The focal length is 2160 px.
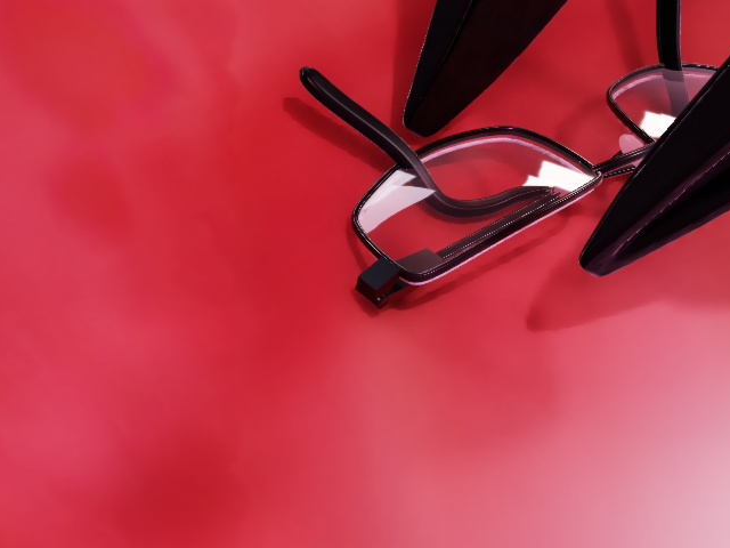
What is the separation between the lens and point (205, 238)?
387 millimetres

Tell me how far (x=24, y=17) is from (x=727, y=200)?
0.13 meters

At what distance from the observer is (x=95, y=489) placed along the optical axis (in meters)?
0.35

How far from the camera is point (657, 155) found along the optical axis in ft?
1.25

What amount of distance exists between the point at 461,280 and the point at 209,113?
57 mm

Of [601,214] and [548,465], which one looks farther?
[601,214]

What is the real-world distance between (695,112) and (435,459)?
7.6cm

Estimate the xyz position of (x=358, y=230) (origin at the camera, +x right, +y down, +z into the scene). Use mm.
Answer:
(-1, -8, 397)

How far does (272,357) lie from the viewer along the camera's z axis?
0.38 metres

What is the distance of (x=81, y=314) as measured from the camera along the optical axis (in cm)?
36.7

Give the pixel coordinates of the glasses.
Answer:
[476,199]

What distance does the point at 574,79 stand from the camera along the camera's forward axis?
451 millimetres

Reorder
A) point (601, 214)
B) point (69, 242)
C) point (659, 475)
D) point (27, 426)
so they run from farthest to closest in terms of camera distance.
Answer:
point (601, 214), point (659, 475), point (69, 242), point (27, 426)

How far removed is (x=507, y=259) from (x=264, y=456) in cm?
7.3

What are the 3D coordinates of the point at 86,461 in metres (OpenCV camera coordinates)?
(-0.045, 0.031, 0.352)

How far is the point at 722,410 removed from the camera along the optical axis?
1.373ft

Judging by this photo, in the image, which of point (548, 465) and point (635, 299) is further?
point (635, 299)

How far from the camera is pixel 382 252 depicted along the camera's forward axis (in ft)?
1.29
